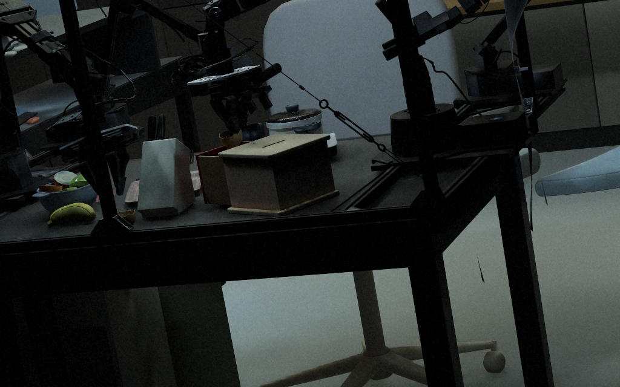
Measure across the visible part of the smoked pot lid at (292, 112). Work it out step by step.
True span ≈ 9.7 cm
Edges: (268, 117), (315, 108)
Span in the image = √((315 − 268)² + (117 − 108)²) = 48 px
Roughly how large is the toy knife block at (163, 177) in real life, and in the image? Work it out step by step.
True span ≈ 14.6 cm
Edges: (160, 139), (167, 215)
Span in the image = √((167 − 160)² + (215 − 139)²) = 76 px
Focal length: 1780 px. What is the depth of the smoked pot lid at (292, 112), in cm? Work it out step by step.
Depth = focal length × true span ÷ span in the image = 1780 × 9.7 ÷ 48 = 359.7 cm
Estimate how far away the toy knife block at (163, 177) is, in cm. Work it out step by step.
Depth = focal length × true span ÷ span in the image = 1780 × 14.6 ÷ 76 = 341.9 cm
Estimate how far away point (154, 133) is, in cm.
334.7
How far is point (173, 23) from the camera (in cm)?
405.8
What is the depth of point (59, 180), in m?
3.51
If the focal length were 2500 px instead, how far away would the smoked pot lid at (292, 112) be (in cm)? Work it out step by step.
Depth = focal length × true span ÷ span in the image = 2500 × 9.7 ÷ 48 = 505.2 cm
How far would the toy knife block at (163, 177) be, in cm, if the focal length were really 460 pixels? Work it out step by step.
Depth = focal length × true span ÷ span in the image = 460 × 14.6 ÷ 76 = 88.4 cm
